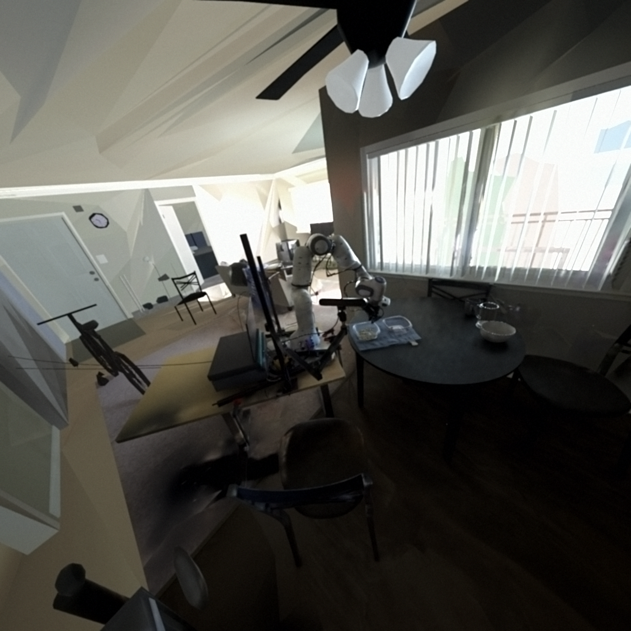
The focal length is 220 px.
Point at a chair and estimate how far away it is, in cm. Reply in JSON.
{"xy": [341, 475], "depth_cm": 104.5}
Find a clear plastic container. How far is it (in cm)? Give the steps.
Location: (398, 329)
Endpoints: (384, 325), (411, 325)
Apparent span = 411 - 384 = 27 px
Actual span ~ 18.0 cm
Distance from the camera = focal length * actual span / apparent span = 220 * 18.0 / 27 = 146.7 cm
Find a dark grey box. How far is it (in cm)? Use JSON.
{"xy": [245, 351], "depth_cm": 133.3}
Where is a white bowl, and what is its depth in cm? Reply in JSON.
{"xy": [497, 330], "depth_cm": 134.6}
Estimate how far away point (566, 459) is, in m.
1.349
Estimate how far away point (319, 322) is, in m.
3.300
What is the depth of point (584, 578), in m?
0.964
